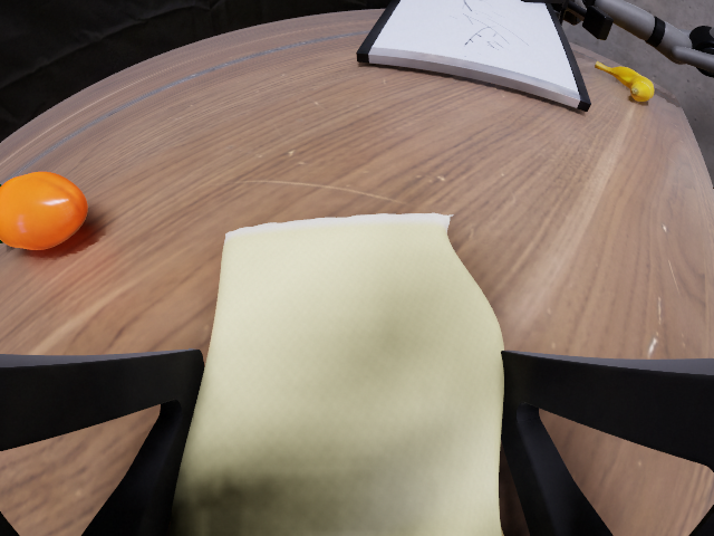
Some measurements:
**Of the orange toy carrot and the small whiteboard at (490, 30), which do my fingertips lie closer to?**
Nearer: the orange toy carrot

